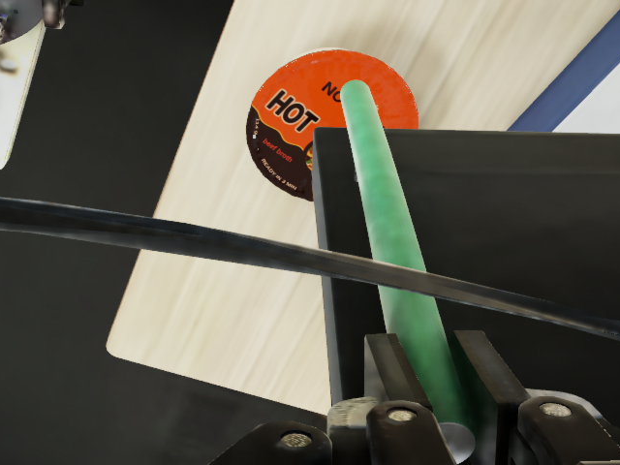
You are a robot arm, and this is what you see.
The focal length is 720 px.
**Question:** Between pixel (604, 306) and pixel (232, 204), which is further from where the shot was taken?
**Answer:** pixel (232, 204)

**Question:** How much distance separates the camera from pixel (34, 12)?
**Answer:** 65.2 centimeters

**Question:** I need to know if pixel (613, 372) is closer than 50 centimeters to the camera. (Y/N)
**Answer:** Y

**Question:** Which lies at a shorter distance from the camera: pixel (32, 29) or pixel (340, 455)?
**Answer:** pixel (340, 455)

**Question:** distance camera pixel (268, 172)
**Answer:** 63.0 centimeters

